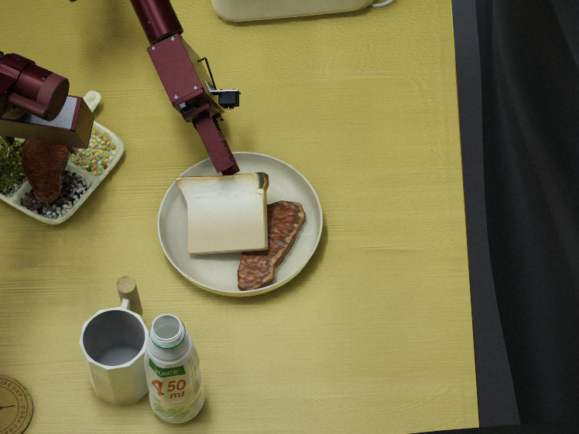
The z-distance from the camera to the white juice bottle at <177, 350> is 2.18 metres.
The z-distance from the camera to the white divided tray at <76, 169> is 2.49 metres.
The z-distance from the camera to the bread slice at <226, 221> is 2.41 metres.
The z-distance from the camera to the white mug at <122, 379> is 2.27 metres.
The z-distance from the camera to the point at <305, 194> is 2.46 metres.
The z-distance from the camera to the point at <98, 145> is 2.51 metres.
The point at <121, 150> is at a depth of 2.50 metres.
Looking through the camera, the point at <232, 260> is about 2.43 metres away.
